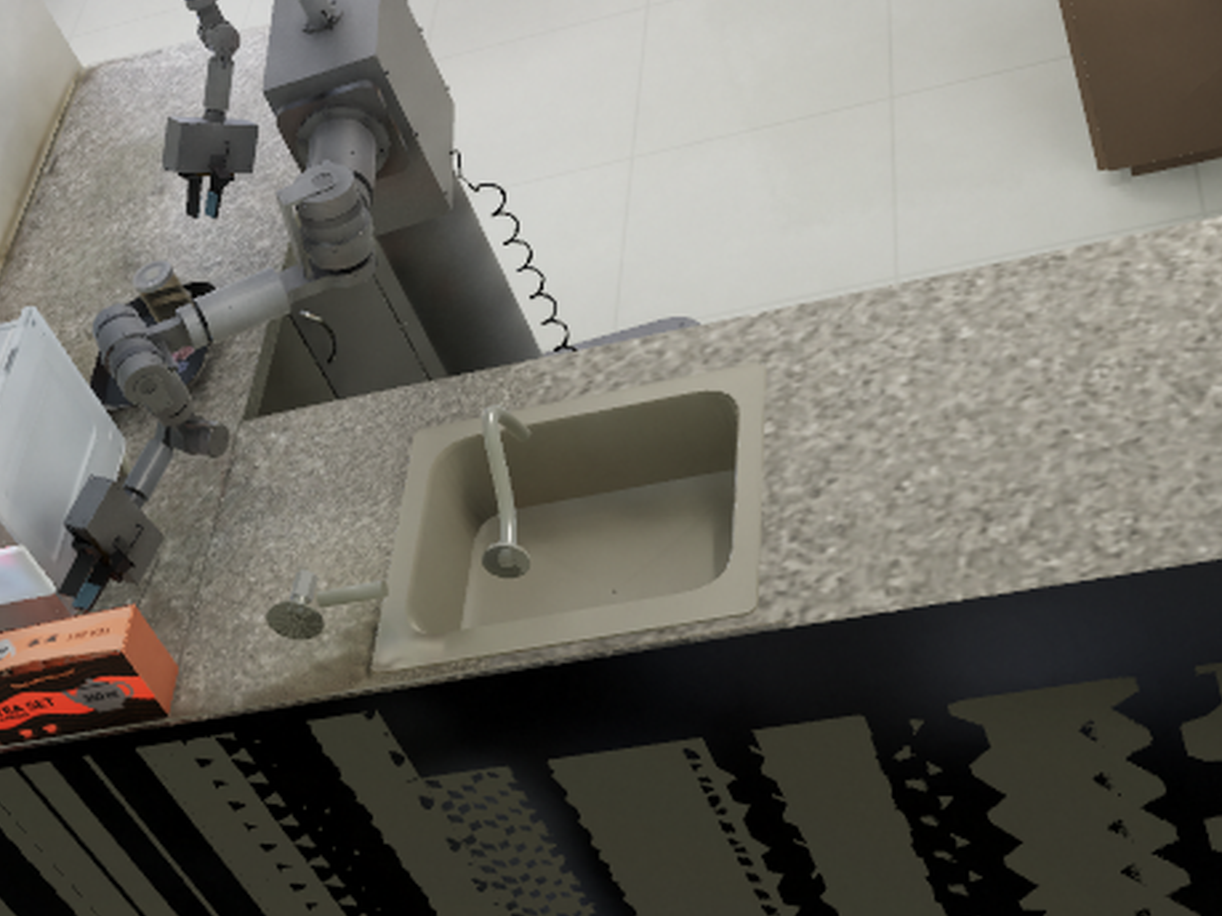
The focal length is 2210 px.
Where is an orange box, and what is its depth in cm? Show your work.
Position in the image: (59, 709)
Edges: (54, 620), (77, 731)
Size in pixels = sqrt((77 - 54)^2 + (731 - 620)^2) = 113 px
True size ≈ 16.2 cm
Distance = focal length * true size / size in pixels = 2210 * 16.2 / 113 = 316.8 cm
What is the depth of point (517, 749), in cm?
297.3
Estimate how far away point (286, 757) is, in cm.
303.7
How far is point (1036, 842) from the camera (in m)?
3.01
